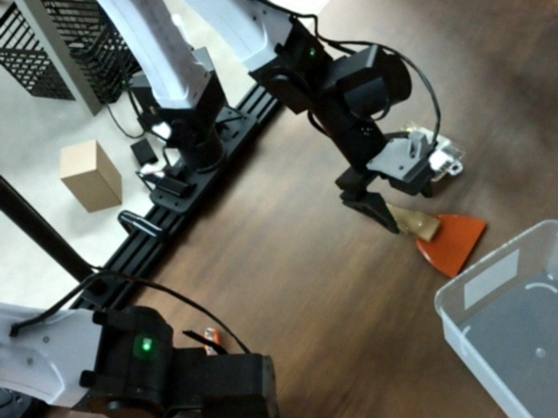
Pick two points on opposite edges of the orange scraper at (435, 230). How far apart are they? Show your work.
Actual size: about 12.2 cm
Endpoints: (393, 206), (470, 250)
Size in pixels = sqrt((470 - 393)^2 + (250 - 206)^2) = 89 px
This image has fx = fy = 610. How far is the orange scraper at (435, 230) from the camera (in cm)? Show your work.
Depth = focal length * actual size / size in pixels = 610 * 12.2 / 89 = 83.6 cm
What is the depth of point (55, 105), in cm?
221.0
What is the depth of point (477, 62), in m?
1.005
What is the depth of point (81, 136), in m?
2.104
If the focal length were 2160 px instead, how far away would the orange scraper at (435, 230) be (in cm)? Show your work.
Depth = focal length * actual size / size in pixels = 2160 * 12.2 / 89 = 296.1 cm
